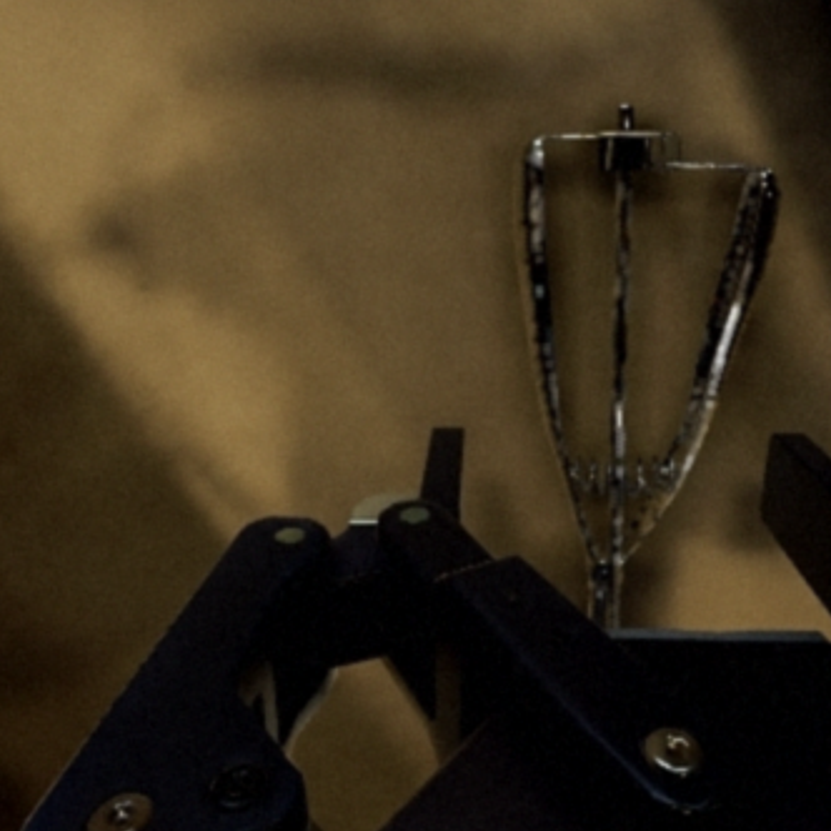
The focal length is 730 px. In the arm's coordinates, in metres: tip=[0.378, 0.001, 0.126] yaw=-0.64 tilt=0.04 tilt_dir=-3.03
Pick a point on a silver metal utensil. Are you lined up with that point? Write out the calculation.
Silver metal utensil: at (667, 476)
Going straight down, the gripper lands at: (589, 395)
Offset right in the picture ≈ 0.021 m
Offset up in the picture ≈ -0.020 m
Picture right, in the arm's axes = (cos(yaw), sin(yaw)) = (cos(-0.64), sin(-0.64)) = (0.802, -0.597)
Picture up, in the arm's axes = (-sin(yaw), cos(yaw)) = (0.597, 0.802)
Move = offset right * picture right + offset up * picture up = 0.021 * (0.802, -0.597) + (-0.020) * (0.597, 0.802) = (0.005, -0.029) m
New position = tip + move = (0.378, 0.001) + (0.005, -0.029) = (0.383, -0.028) m
Length of the move = sqrt(0.005^2 + (-0.029)^2) = 0.029 m
Lined up (within 0.02 m)? 0.029 >= 0.02, so no
